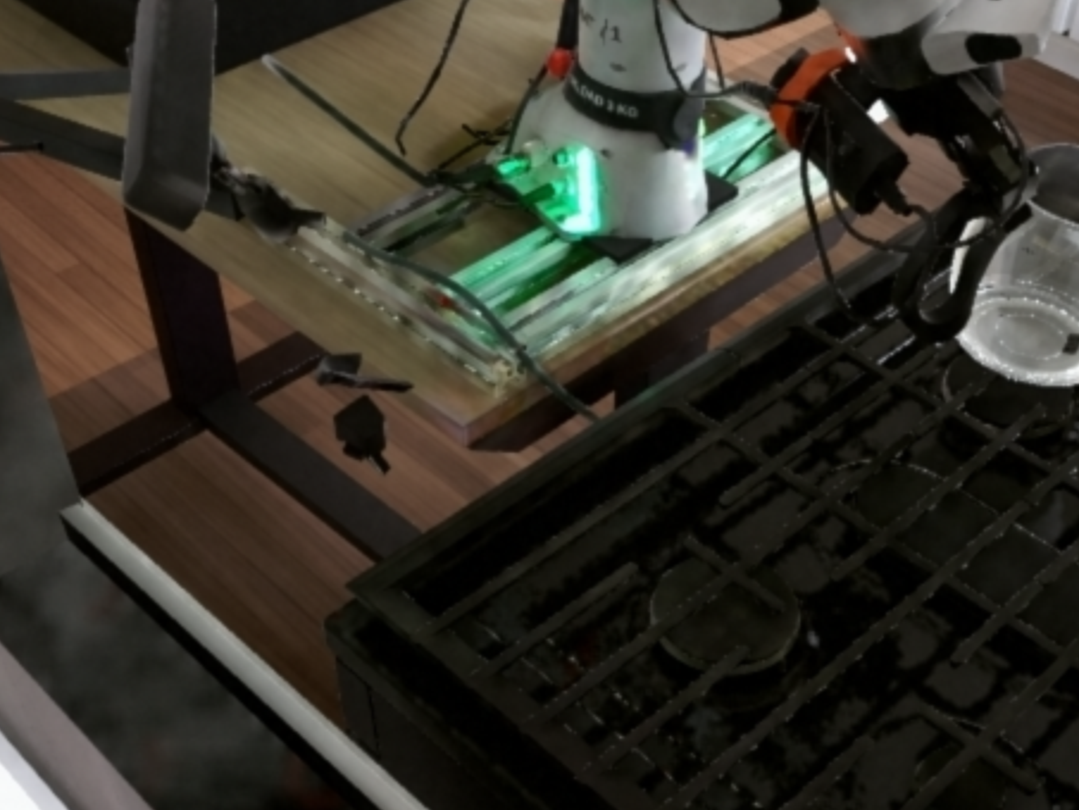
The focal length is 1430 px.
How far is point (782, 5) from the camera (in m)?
0.837
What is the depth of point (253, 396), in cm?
236.4
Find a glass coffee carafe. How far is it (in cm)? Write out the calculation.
Location: (1037, 325)
Endpoints: (1020, 380), (1040, 207)
Span in pixels = √((1040 - 1020)² + (380 - 207)²) = 174 px
Actual span ≈ 13.3 cm
Distance = focal length · actual span / span in pixels = 1430 · 13.3 / 174 = 109.3 cm
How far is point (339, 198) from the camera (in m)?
1.416
